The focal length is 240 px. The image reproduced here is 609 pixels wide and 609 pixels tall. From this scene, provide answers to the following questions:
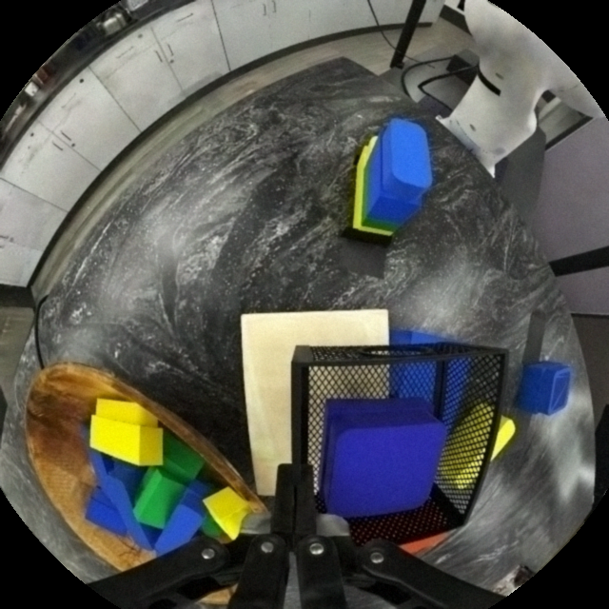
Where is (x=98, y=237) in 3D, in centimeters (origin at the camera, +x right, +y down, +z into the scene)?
(-27.5, -8.9, 23.7)

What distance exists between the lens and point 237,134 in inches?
9.79

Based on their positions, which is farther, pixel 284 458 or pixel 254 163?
pixel 254 163

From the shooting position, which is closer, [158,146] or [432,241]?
[432,241]

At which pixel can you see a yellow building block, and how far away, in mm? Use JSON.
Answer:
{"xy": [122, 431], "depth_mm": 163}

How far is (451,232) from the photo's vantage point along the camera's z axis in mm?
247

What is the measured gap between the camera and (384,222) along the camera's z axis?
186 millimetres

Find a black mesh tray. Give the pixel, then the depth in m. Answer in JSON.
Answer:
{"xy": [442, 371], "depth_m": 0.141}

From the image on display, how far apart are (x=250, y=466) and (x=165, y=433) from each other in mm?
102

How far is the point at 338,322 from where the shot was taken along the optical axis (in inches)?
6.99

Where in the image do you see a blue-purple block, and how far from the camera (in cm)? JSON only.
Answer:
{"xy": [367, 475], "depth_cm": 9.8}

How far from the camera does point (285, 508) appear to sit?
0.222ft

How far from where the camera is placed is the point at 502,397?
0.271 ft

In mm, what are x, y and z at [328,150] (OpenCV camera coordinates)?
(29, -181, 249)

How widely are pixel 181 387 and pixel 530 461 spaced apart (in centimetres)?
55.8

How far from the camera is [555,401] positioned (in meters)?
0.178

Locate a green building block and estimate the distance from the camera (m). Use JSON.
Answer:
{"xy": [154, 491], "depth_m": 0.153}

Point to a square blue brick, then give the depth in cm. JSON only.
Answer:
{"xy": [552, 383], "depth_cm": 18.1}

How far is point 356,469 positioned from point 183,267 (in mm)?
239

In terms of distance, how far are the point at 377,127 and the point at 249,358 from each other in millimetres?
315

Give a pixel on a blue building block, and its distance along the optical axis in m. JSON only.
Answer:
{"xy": [396, 173], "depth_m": 0.128}

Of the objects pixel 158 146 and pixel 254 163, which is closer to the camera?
pixel 254 163

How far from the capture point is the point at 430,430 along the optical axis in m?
0.099
